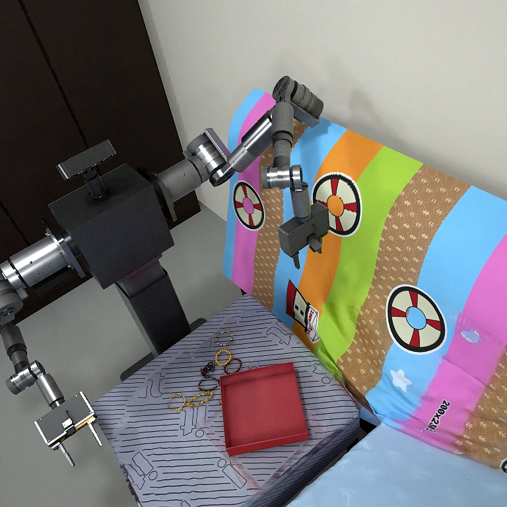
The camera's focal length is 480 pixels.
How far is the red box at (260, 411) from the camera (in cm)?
151.1
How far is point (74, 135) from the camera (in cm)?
228.9
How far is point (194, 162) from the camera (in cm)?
157.8
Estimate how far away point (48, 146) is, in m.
2.239
